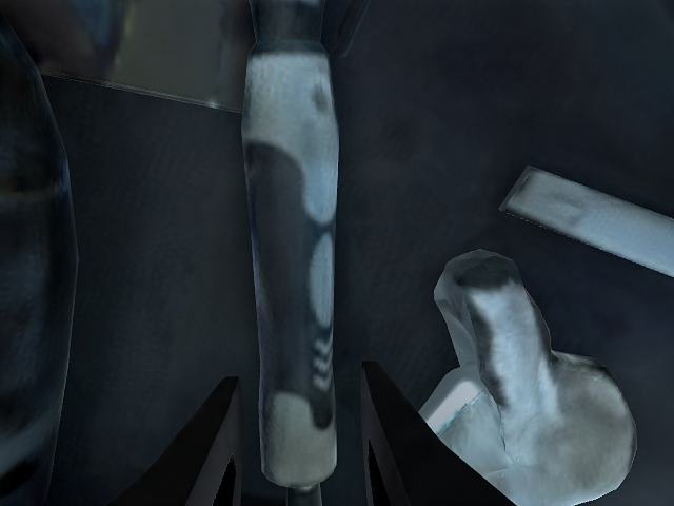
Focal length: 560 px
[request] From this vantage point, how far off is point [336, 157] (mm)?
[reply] About 101 millimeters from the camera.
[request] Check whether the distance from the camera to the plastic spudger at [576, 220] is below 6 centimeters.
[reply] no
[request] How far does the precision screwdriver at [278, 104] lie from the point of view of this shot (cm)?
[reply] Somewhere near 9.3 centimeters.
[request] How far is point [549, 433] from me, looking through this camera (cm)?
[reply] 10.2 centimeters, roughly.
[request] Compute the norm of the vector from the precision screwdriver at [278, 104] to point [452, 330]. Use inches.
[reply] About 2.3 inches, straight-line.
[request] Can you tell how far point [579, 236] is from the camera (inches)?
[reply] Roughly 4.2 inches.
